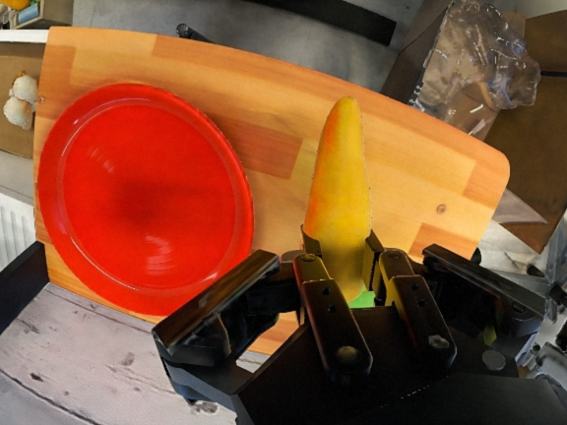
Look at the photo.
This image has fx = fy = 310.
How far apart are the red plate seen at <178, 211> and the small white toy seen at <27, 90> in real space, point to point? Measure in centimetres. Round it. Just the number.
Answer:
25
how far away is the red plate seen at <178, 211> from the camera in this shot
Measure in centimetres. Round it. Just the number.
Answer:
22
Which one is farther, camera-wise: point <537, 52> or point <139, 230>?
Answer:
point <537, 52>
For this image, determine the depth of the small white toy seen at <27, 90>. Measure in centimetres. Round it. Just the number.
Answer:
24
